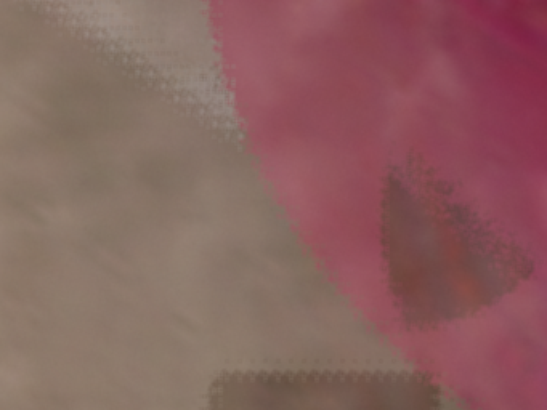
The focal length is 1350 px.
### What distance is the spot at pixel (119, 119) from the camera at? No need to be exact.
It's roughly 13 cm from the lens.

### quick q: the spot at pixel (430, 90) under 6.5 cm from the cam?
No

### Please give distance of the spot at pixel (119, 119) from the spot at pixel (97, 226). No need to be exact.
My estimate is 1 cm.

